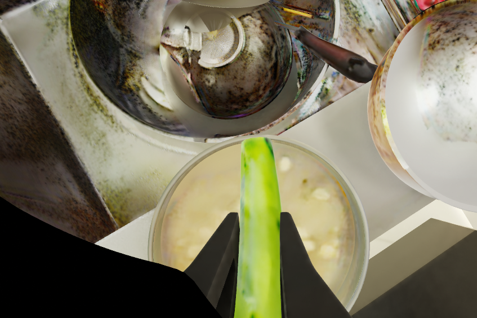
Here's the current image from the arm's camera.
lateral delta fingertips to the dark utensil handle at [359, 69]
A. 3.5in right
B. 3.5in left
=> A.
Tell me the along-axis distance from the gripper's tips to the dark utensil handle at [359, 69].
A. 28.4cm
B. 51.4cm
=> A.
